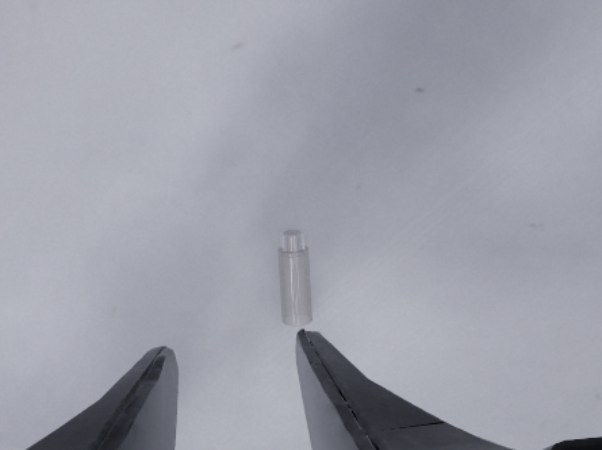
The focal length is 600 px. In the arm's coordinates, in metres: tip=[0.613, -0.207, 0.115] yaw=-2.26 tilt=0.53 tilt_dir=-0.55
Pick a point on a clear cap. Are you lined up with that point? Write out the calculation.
Clear cap: at (292, 279)
Going straight down, the gripper lands at: (249, 253)
Error right in the picture ≈ 0.014 m
Error up in the picture ≈ -0.006 m
Picture right, in the arm's axes = (cos(yaw), sin(yaw)) = (cos(-2.26), sin(-2.26)) = (-0.636, -0.772)
Picture up, in the arm's axes = (-sin(yaw), cos(yaw)) = (0.772, -0.636)
Move = error right × picture right + error up × picture up = 0.014 × (-0.636, -0.772) + (-0.006) × (0.772, -0.636) = (-0.014, -0.007) m
Target = tip + move = (0.613, -0.207) + (-0.014, -0.007) = (0.599, -0.214) m
Length of the move = √((-0.014)² + (-0.007)²) = 0.016 m
Lined up (within 0.02 m)? 0.016 < 0.02, so yes
